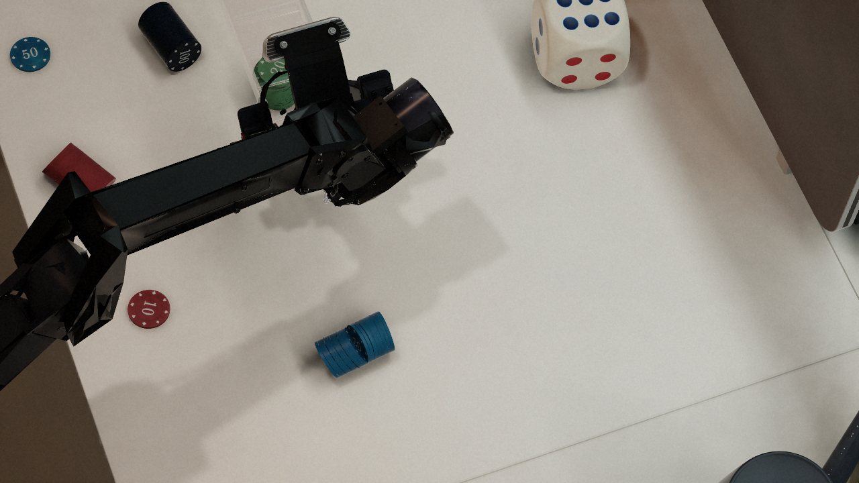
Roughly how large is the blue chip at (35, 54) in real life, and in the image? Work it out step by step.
Real span ≈ 3.9 cm
Edge pixels: (10, 54), (50, 54)
Span in pixels = 50 - 10 = 40 px
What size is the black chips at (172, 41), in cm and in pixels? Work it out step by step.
Real span ≈ 6.8 cm
Edge pixels: (148, 8), (191, 65)
Span in pixels = √((191 - 148)² + (65 - 8)²) = 71 px
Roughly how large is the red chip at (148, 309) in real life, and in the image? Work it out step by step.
Real span ≈ 3.9 cm
Edge pixels: (127, 309), (170, 309)
Span in pixels = 170 - 127 = 43 px
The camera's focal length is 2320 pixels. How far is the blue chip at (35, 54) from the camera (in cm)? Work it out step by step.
Distance = focal length · real span / span in pixels = 2320 · 3.9 / 40 = 226.2 cm
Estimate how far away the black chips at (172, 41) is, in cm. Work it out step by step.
Distance = focal length · real span / span in pixels = 2320 · 6.8 / 71 = 222.2 cm
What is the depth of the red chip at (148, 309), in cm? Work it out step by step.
Distance = focal length · real span / span in pixels = 2320 · 3.9 / 43 = 210.4 cm
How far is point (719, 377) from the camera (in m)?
2.122
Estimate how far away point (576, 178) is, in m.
2.214
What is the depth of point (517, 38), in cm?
228.5
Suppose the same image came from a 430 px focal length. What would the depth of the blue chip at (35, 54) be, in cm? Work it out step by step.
Distance = focal length · real span / span in pixels = 430 · 3.9 / 40 = 41.9 cm
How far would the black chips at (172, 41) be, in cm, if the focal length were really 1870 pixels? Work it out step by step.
Distance = focal length · real span / span in pixels = 1870 · 6.8 / 71 = 179.1 cm
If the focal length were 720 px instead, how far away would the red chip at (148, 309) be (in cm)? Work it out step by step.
Distance = focal length · real span / span in pixels = 720 · 3.9 / 43 = 65.3 cm
